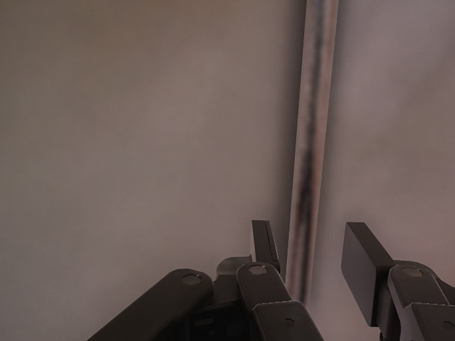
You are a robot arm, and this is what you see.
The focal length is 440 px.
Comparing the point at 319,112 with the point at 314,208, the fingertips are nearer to the point at 314,208.
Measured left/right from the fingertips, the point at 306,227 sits 0.002 m right.
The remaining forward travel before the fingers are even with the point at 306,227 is 0.012 m.
